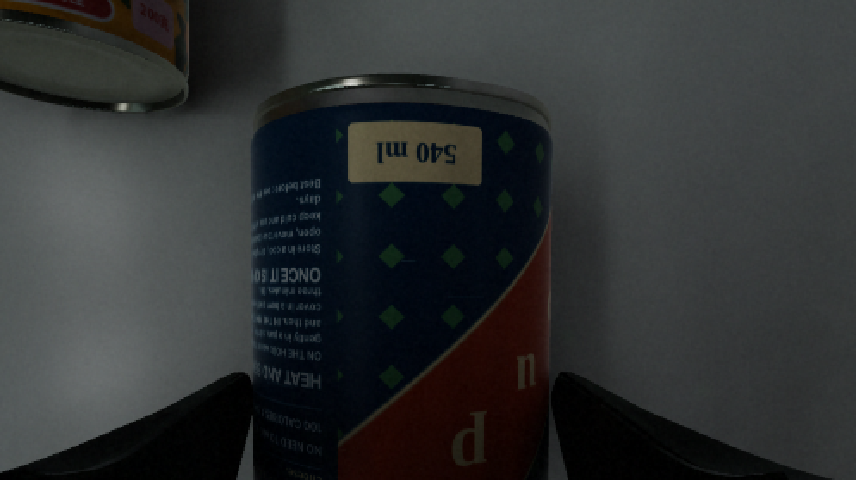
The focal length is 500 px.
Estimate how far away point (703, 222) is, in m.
0.20
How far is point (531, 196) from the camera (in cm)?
11.8
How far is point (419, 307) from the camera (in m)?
0.11
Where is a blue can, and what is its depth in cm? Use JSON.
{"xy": [424, 449], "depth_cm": 10.7}
